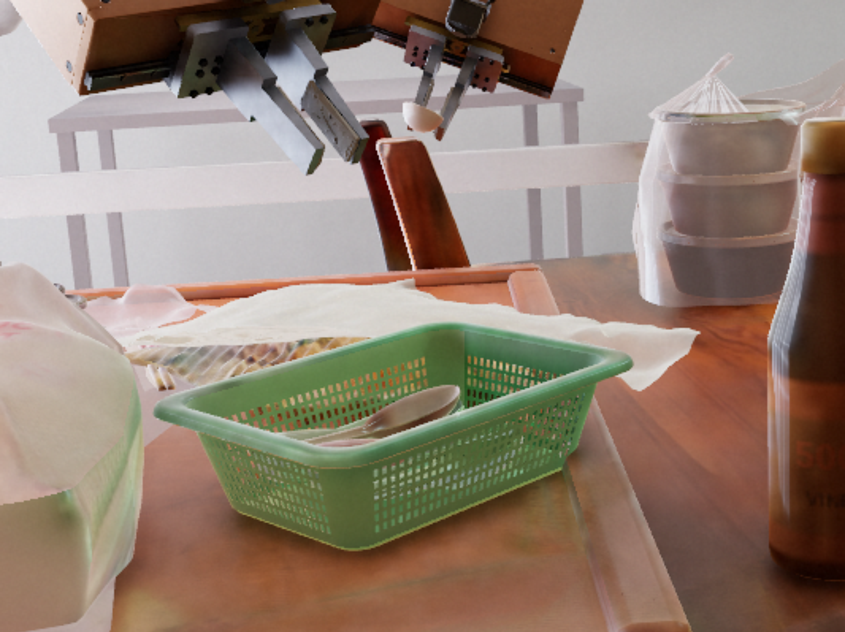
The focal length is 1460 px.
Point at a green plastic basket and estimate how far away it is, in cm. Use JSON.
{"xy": [341, 483], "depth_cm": 62.1}
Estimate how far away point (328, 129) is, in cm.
64.5
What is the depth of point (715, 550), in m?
0.844
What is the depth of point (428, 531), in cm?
66.4
